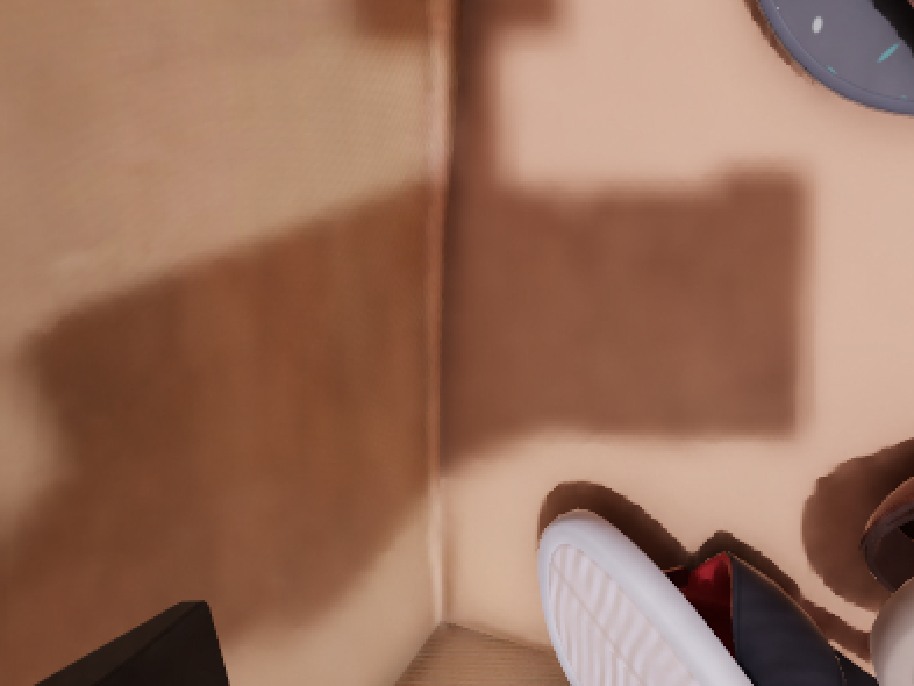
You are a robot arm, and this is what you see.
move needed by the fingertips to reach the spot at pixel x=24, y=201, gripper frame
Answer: 80 mm to the left / 35 mm up / 46 mm forward
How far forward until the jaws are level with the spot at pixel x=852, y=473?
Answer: 143 mm
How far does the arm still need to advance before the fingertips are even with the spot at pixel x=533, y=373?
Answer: 173 mm
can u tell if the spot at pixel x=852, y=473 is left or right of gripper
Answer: Right
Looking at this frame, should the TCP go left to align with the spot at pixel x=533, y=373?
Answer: Yes
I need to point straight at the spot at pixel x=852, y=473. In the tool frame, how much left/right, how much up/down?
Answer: 68 mm to the right / 70 mm down
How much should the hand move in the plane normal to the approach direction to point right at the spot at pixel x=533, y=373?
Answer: 18 mm to the left / 55 mm down
